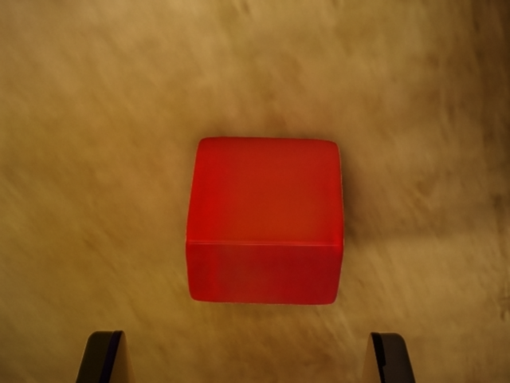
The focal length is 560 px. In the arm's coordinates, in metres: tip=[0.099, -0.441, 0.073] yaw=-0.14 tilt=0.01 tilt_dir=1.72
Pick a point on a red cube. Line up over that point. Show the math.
Red cube: pixel (252, 215)
Going straight down, the gripper lands at: (248, 280)
Error right in the picture ≈ 0.001 m
Error up in the picture ≈ 0.016 m
Picture right, in the arm's axes = (cos(yaw), sin(yaw)) = (cos(-0.14), sin(-0.14)) = (0.990, -0.140)
Picture up, in the arm's axes = (-sin(yaw), cos(yaw)) = (0.140, 0.990)
Move = error right × picture right + error up × picture up = 0.001 × (0.990, -0.140) + 0.016 × (0.140, 0.990) = (0.003, 0.016) m
Goal = tip + move = (0.099, -0.441) + (0.003, 0.016) = (0.102, -0.425) m
Length of the move = √(0.003² + 0.016²) = 0.016 m
Lined up to begin with (within 0.02 m)? 0.016 < 0.02, so yes
